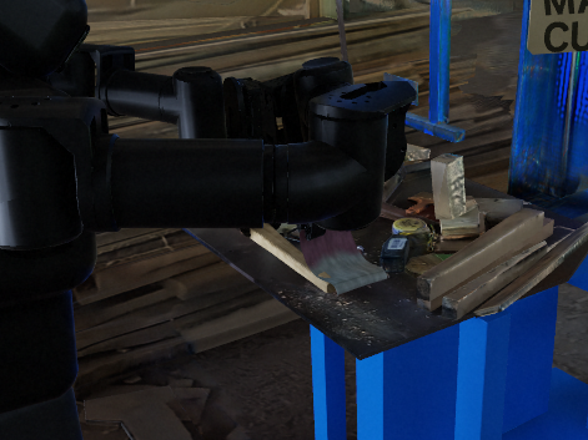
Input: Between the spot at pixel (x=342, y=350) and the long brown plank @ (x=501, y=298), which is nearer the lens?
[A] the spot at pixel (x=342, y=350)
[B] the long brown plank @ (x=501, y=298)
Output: B
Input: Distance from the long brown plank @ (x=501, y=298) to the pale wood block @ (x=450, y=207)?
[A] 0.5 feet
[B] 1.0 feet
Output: B
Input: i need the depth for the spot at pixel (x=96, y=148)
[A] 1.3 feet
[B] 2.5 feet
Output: B
